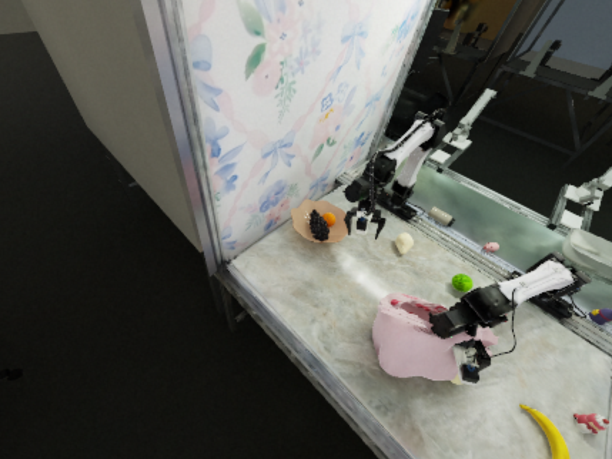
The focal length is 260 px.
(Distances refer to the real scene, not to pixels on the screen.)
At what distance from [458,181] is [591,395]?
0.998m

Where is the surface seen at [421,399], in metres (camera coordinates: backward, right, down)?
(-0.753, 0.314, 0.474)

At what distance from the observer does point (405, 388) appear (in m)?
0.765

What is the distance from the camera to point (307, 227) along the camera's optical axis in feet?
3.588

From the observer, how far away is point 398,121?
226.7 cm

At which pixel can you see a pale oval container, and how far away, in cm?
(582, 243), 124.7 cm

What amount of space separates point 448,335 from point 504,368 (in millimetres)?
358

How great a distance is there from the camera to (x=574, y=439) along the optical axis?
759mm

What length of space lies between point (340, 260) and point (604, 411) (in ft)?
2.777

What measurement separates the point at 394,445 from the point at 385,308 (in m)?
0.374

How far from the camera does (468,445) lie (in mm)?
705

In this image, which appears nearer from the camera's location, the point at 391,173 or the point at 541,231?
the point at 391,173

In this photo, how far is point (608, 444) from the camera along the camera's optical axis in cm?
80.2

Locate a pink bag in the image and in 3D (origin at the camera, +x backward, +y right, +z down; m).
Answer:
(408, 347), at (-0.717, 0.267, 0.313)

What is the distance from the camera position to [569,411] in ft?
2.639

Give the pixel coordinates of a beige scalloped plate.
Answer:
[337,234]

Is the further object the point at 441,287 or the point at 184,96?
the point at 441,287

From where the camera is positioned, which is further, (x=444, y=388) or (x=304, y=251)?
(x=304, y=251)

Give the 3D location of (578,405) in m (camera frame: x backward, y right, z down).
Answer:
(-0.819, 0.774, 0.506)

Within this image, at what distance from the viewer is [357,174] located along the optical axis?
55.09 inches
